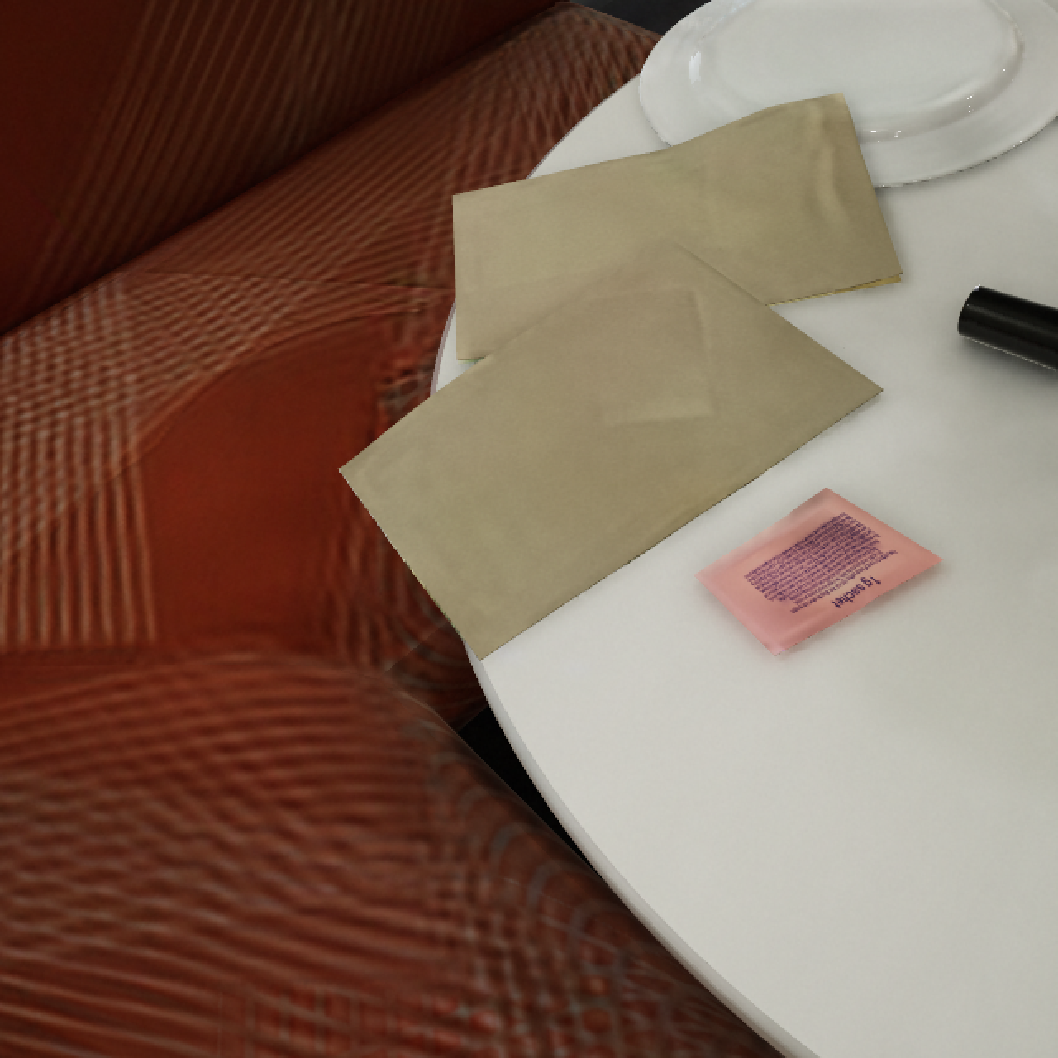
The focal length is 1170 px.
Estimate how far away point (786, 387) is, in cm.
40.0
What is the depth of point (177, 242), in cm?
100.8
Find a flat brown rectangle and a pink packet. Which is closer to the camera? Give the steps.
Flat brown rectangle: pixel (764, 184), depth ≈ 47.0 cm
Pink packet: pixel (822, 590), depth ≈ 34.4 cm
Comparison: 34.4 < 47.0
Answer: pink packet
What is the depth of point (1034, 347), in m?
0.380
